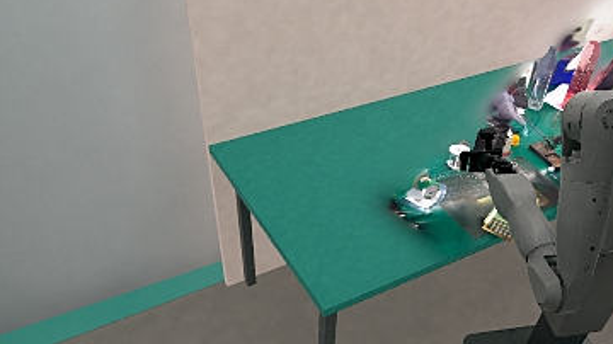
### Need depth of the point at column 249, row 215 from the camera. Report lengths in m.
2.30

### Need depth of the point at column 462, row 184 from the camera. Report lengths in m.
1.92

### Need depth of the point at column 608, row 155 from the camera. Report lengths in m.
1.20

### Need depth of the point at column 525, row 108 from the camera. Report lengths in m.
2.27

